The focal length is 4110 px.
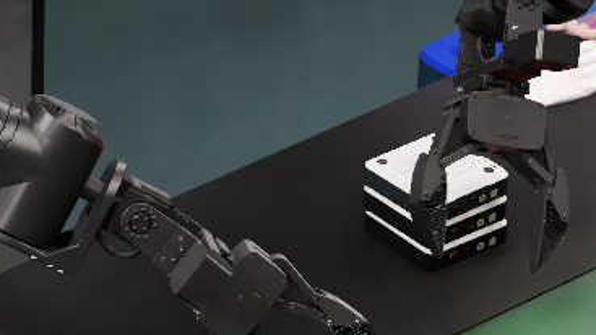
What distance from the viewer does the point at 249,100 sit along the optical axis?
18.508ft

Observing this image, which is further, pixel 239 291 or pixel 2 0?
pixel 2 0

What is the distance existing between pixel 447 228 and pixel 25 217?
53.6 cm

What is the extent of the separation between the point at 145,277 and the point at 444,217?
0.312 meters

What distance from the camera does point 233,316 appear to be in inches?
139.76

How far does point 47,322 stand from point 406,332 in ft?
1.093

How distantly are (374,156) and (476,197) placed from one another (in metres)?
0.212

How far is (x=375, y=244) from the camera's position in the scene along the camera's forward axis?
394.4cm

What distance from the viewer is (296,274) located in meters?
3.568

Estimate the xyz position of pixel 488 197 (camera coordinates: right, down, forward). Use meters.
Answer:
(0.181, 0.029, 3.910)

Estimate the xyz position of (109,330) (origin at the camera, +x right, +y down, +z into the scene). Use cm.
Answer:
(-17.4, 15.1, 379.5)

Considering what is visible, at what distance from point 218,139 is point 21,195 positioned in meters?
2.051

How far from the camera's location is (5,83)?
13.623 ft

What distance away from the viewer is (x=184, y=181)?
5450 millimetres

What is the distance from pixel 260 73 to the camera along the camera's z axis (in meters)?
5.704

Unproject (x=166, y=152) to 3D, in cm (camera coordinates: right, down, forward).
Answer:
(-17.6, -2.1, 551.3)

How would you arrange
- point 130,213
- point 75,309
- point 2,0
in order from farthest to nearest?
point 2,0 > point 75,309 > point 130,213

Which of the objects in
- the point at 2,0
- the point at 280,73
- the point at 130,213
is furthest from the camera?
the point at 280,73

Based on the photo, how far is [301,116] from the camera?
18.405 feet

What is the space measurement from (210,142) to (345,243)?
5.274 feet

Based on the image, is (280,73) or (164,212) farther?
(280,73)

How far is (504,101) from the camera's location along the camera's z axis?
3774 millimetres
